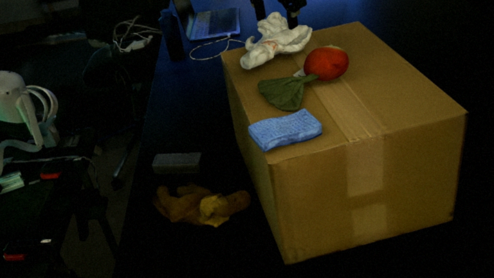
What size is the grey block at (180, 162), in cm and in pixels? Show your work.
Real size ≈ 13.1 cm
Edges: (151, 164), (203, 162)
Apparent size = sqrt((203 - 151)^2 + (164 - 162)^2) = 52 px
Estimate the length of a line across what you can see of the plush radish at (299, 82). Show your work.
Real size ≈ 18.1 cm
Edges: (268, 101), (347, 55)
Apparent size = sqrt((347 - 268)^2 + (101 - 55)^2) = 91 px
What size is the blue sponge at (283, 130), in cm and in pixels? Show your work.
Real size ≈ 11.7 cm
Edges: (252, 139), (318, 121)
Apparent size = sqrt((318 - 252)^2 + (139 - 121)^2) = 68 px
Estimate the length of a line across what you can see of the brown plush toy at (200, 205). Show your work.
Real size ≈ 8.7 cm
Edges: (198, 225), (203, 187)
Apparent size = sqrt((203 - 198)^2 + (225 - 187)^2) = 38 px
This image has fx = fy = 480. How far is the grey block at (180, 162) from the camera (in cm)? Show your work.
Distance = focal length * real size / apparent size = 480 * 13.1 / 52 = 120.9 cm
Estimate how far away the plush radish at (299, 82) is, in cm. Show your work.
Distance = focal length * real size / apparent size = 480 * 18.1 / 91 = 95.5 cm
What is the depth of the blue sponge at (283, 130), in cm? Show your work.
Distance = focal length * real size / apparent size = 480 * 11.7 / 68 = 82.6 cm
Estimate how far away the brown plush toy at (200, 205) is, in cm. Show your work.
Distance = focal length * real size / apparent size = 480 * 8.7 / 38 = 109.9 cm
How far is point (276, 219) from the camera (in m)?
0.855
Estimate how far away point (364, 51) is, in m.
1.048
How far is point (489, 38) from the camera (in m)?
1.573
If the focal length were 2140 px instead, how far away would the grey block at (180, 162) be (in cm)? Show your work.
Distance = focal length * real size / apparent size = 2140 * 13.1 / 52 = 539.1 cm
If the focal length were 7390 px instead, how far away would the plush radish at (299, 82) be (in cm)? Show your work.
Distance = focal length * real size / apparent size = 7390 * 18.1 / 91 = 1469.9 cm
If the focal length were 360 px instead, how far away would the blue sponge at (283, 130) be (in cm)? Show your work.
Distance = focal length * real size / apparent size = 360 * 11.7 / 68 = 61.9 cm
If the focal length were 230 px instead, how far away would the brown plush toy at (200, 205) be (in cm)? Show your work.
Distance = focal length * real size / apparent size = 230 * 8.7 / 38 = 52.7 cm
